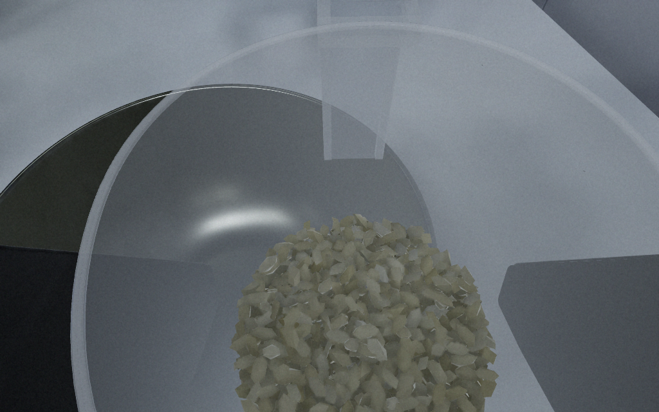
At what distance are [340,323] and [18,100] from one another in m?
0.420

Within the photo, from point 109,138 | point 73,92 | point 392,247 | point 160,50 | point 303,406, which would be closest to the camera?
point 303,406

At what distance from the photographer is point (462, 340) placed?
87mm

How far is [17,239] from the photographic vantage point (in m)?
0.206

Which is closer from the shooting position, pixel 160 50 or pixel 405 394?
pixel 405 394

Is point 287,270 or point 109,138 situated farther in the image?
point 109,138

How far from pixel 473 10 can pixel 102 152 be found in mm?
400

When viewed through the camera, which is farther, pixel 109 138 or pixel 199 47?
pixel 199 47

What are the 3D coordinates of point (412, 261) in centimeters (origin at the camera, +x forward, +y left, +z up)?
(9.9, -2.0, -1.4)

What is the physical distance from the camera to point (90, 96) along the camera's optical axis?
36.9 cm

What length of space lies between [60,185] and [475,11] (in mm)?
427

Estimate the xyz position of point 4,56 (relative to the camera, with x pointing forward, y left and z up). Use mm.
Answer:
(400, 325, 149)

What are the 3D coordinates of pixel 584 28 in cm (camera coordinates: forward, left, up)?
(46.8, -29.8, 20.8)

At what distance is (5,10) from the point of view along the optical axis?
44.3 cm

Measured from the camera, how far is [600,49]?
0.455 m

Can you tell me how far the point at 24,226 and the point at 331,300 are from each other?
199 mm

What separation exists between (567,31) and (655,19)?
0.110 m

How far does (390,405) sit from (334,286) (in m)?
0.027

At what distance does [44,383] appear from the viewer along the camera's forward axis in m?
0.040

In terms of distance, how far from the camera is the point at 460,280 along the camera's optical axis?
93mm

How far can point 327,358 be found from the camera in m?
0.086

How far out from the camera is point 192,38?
41.5cm

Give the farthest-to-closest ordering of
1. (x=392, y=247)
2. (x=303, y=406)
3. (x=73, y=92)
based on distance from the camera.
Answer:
(x=73, y=92)
(x=392, y=247)
(x=303, y=406)
